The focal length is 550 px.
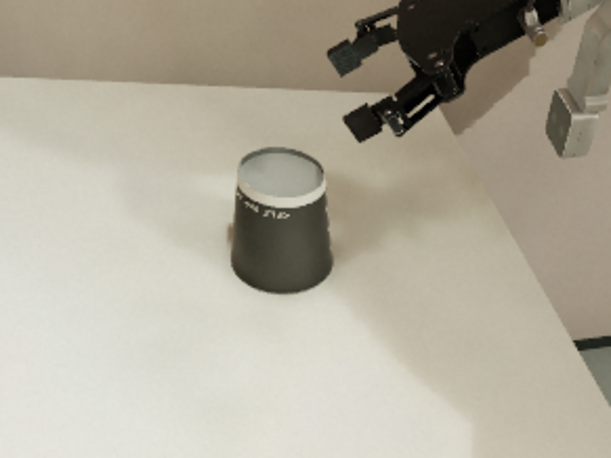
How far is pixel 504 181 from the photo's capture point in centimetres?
85.4

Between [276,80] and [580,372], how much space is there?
487 millimetres

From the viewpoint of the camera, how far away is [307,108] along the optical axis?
693mm

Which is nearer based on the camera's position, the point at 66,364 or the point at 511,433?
the point at 511,433

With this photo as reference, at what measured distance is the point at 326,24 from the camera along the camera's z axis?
0.675 m

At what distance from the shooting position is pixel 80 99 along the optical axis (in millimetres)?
667

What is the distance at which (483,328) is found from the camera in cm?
44.5

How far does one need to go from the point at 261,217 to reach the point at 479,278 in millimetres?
204

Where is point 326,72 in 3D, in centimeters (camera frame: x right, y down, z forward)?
(3.4, -18.2, 71.2)

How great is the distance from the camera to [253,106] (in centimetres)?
68.6

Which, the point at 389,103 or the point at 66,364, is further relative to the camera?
the point at 66,364

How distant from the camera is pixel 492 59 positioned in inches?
28.28

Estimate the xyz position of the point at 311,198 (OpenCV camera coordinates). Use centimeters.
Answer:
(0.9, -2.0, 42.7)

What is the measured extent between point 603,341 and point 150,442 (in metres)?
1.197

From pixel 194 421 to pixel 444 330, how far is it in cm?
20.1

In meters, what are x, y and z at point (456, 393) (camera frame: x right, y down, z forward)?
(0.114, 0.125, 0.395)

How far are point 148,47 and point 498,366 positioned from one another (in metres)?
0.500

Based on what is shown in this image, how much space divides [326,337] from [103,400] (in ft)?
0.508

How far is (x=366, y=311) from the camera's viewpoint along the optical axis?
17.99 inches

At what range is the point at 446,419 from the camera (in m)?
0.379
